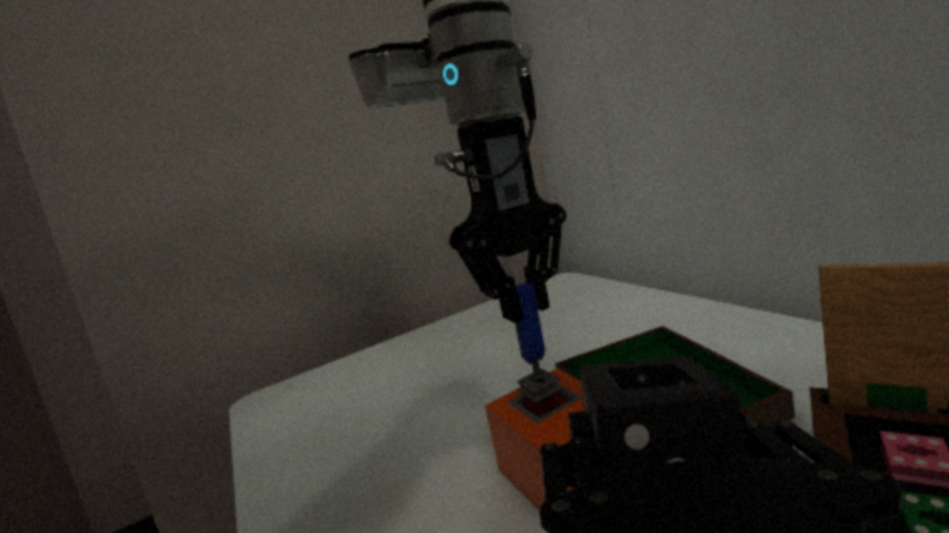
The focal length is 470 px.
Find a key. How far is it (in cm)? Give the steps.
Location: (528, 350)
Edge pixels: (520, 283), (538, 381)
Apparent size = √((538 - 520)² + (381 - 283)²) = 100 px
Real size ≈ 7.9 cm
Depth = focal length · real size / apparent size = 470 · 7.9 / 100 = 37.1 cm
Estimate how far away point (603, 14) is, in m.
0.693
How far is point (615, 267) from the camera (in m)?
0.807
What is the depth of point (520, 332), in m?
0.355
